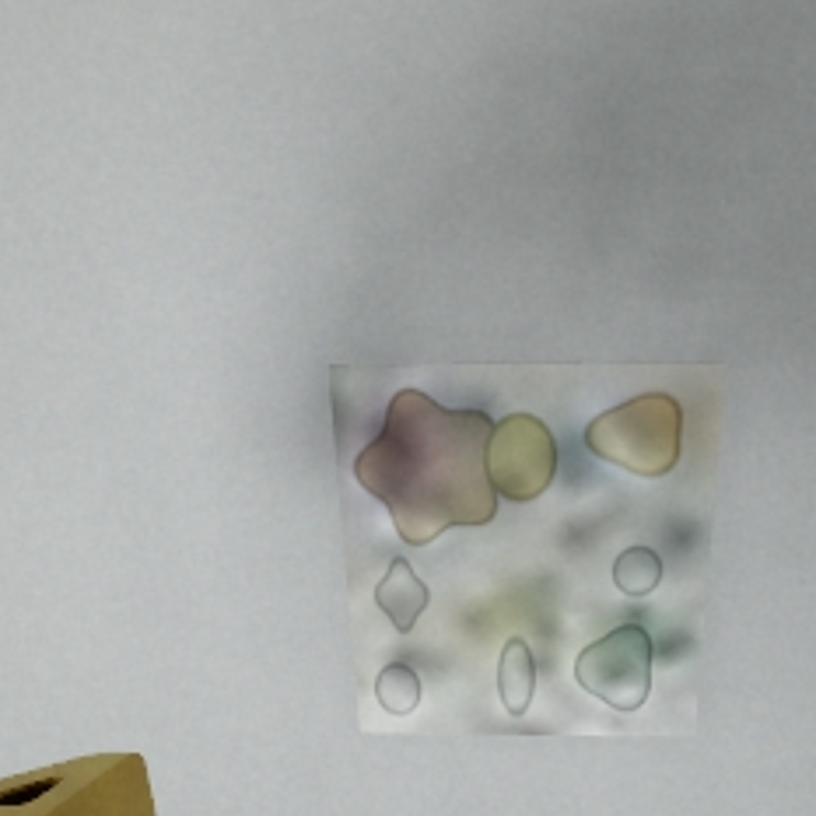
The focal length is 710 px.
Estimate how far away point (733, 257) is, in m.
0.119
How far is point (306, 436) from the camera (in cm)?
13.1
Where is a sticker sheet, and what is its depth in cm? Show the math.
Pixel: (555, 541)
Edge pixels: (343, 548), (710, 548)
Apparent size = 710 - 343 = 367 px
Physical size ≈ 6.9 cm
Distance = focal length × physical size / apparent size = 710 × 6.9 / 367 = 13.3 cm
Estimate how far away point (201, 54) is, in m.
0.112
